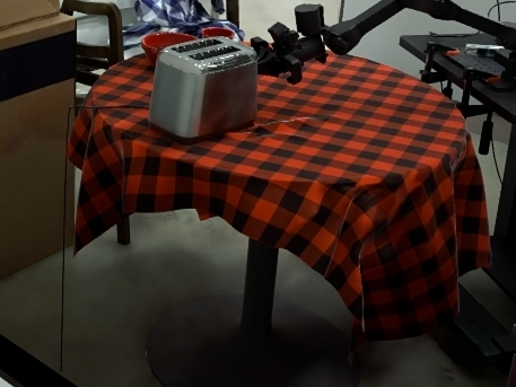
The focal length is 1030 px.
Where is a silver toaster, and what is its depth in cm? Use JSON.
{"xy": [193, 77], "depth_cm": 220.7}
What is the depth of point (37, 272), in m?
3.15
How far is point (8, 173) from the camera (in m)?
3.00
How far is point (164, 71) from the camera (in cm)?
226.3
